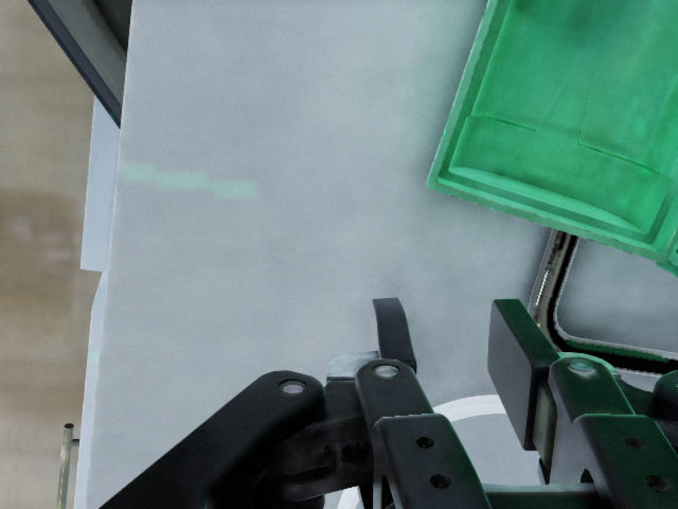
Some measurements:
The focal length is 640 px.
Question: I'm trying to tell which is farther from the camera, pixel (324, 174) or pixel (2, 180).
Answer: pixel (2, 180)

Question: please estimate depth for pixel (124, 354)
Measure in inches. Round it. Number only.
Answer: 9

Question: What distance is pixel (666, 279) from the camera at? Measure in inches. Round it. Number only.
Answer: 10

